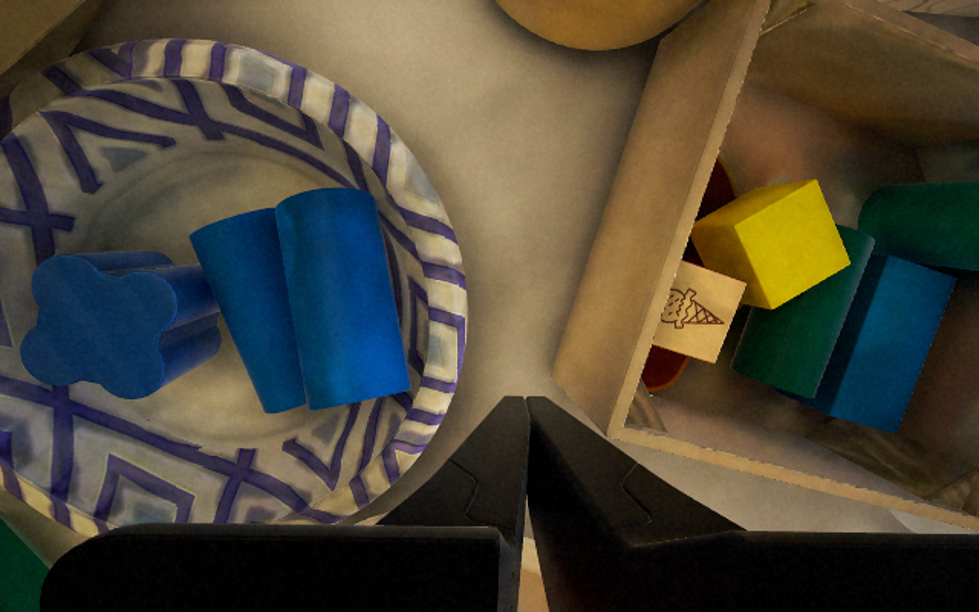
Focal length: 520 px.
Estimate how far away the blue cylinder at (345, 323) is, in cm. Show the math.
True span ≈ 5.9 cm
Edges: (320, 188), (360, 400)
Apparent span = √((360 - 320)² + (400 - 188)²) = 216 px
Depth = focal length × true span / apparent span = 520 × 5.9 / 216 = 14.2 cm
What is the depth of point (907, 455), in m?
0.184
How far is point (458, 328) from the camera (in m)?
0.158
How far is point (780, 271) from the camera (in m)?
0.158
